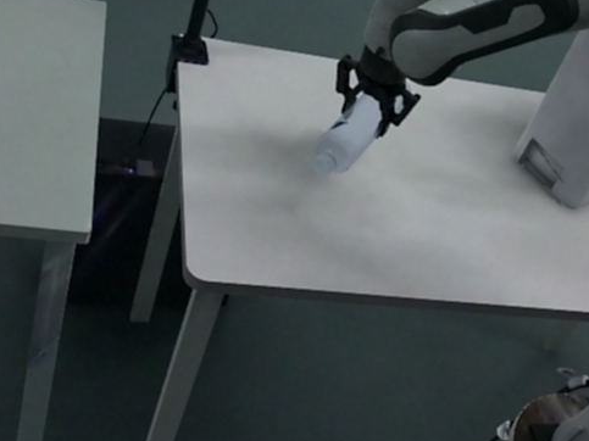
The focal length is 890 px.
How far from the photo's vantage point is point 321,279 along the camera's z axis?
1318 mm

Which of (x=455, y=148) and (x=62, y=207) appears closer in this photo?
(x=62, y=207)

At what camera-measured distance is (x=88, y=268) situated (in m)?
2.026

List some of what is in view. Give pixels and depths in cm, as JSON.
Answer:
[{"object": "clear plastic bottle", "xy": [343, 139], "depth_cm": 131.4}]

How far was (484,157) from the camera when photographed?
5.411 ft

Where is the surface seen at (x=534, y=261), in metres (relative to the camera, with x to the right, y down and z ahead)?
(0.398, 0.067, 1.479)

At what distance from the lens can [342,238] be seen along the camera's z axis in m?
1.392

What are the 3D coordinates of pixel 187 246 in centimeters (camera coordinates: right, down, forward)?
(-15.4, 3.7, 129.1)

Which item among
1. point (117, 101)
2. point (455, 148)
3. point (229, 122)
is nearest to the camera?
point (229, 122)

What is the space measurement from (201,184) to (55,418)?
766 millimetres

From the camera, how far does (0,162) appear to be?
130.4 cm

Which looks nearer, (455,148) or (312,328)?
(455,148)

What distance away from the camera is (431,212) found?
1494 millimetres

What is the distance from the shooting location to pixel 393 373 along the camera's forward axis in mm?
2218

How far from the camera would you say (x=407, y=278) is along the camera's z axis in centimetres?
136.9

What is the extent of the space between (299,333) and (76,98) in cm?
98.2

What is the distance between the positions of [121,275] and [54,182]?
0.778 metres

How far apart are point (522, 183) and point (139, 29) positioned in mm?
1718
